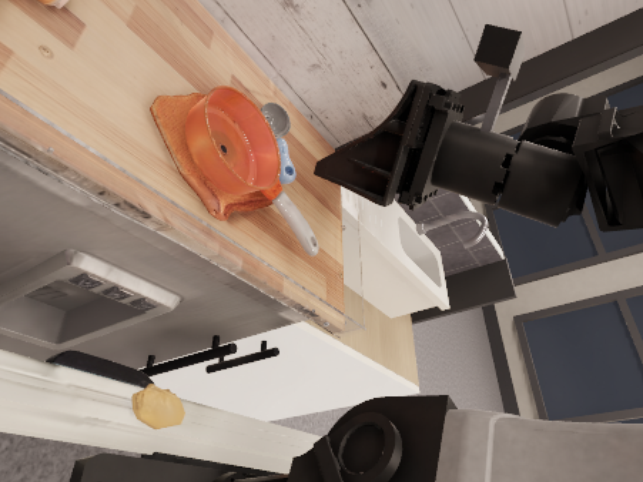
Which is farther away in this picture, point x=198, y=372 or the orange cloth at x=170, y=110? Point x=198, y=372
Say whether point x=7, y=20 is located less than 0.2 m from the camera that shot this. No
When you look at this picture and think about how far things are from the camera, which would you say is nearer, point x=270, y=481 or point x=622, y=206? Point x=270, y=481
